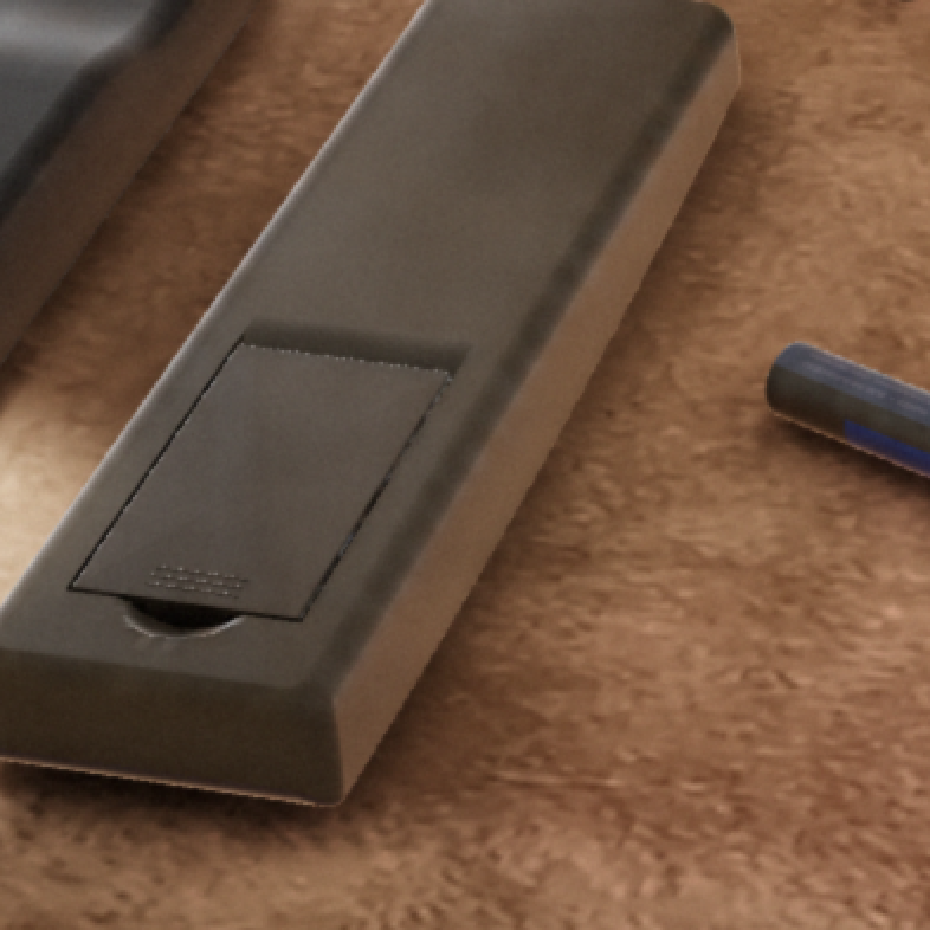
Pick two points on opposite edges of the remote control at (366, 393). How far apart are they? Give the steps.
Actual size ~ 5.0 cm
Edge pixels: (215, 298), (525, 492)
Apparent size = sqrt((525 - 215)**2 + (492 - 298)**2) = 366 px
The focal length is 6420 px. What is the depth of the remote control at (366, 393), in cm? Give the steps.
Distance from the camera = focal length * actual size / apparent size = 6420 * 5.0 / 366 = 87.7 cm
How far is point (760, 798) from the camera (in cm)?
78.1
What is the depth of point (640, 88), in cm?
90.0
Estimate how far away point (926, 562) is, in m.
0.826
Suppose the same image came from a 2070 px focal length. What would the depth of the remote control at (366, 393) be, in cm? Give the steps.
Distance from the camera = focal length * actual size / apparent size = 2070 * 5.0 / 366 = 28.3 cm
